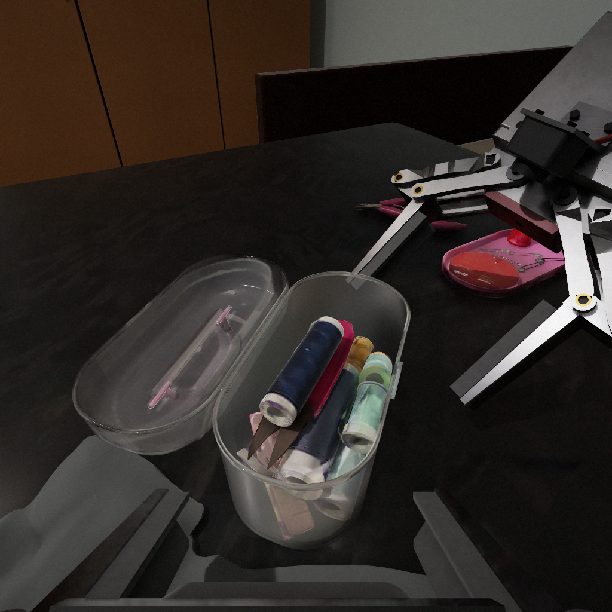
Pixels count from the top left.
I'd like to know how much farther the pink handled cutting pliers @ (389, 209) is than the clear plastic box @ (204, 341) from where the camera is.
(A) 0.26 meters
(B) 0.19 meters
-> B
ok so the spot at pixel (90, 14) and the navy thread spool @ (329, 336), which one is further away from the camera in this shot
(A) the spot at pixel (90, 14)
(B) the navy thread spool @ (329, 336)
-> A
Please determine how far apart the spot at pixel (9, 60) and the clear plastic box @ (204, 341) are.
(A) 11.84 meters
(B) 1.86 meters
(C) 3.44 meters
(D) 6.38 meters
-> B
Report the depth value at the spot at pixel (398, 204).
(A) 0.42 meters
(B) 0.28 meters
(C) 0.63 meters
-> A
